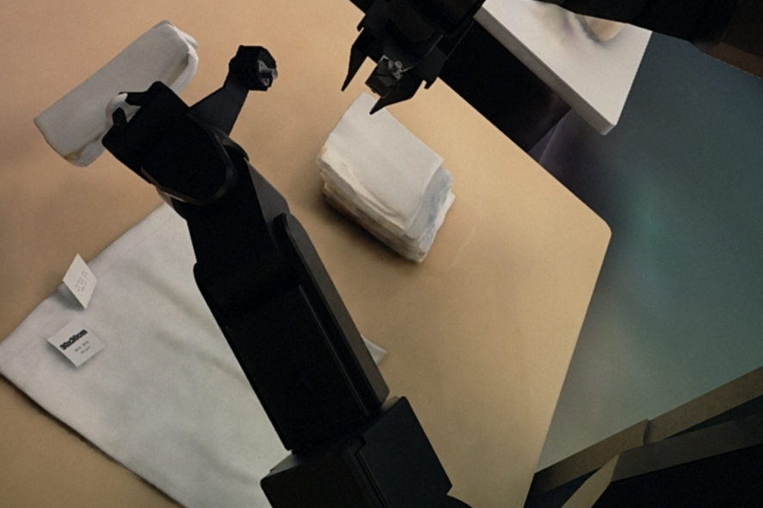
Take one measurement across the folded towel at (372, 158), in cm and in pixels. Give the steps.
Actual size ≈ 14.8 cm
Opposite edges: (335, 125), (422, 202)
Size in pixels = √((422 − 335)² + (202 − 125)²) = 116 px
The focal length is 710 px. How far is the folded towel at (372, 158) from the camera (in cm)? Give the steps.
Distance = focal length × actual size ÷ size in pixels = 710 × 14.8 ÷ 116 = 90.6 cm
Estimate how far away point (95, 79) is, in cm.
63.5
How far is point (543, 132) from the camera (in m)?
1.754
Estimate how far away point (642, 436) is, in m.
0.774
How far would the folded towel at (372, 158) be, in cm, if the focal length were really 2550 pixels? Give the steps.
Distance = focal length × actual size ÷ size in pixels = 2550 × 14.8 ÷ 116 = 325.3 cm
